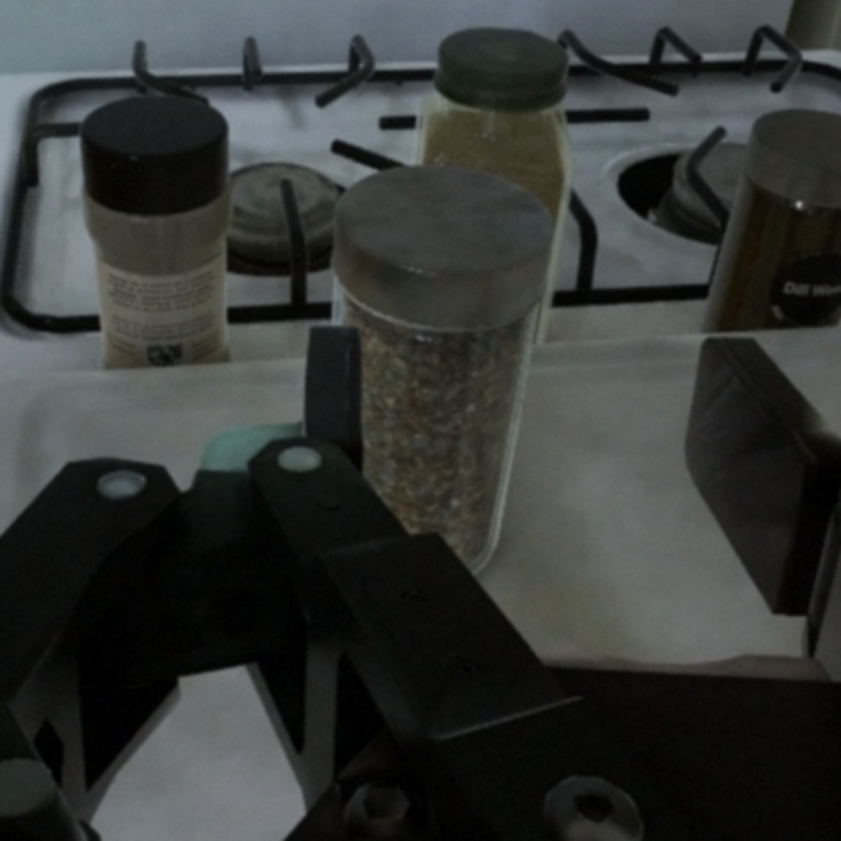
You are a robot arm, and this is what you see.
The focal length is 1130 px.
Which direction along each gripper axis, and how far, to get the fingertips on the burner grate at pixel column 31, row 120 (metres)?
left: 0.174, down: 0.052, forward: 0.399
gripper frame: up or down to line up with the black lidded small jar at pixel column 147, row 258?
down
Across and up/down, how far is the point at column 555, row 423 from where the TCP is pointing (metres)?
right: 0.036, down: 0.076
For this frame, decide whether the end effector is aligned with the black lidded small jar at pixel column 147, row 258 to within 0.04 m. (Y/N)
N
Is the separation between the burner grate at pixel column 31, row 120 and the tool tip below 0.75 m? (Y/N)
Y
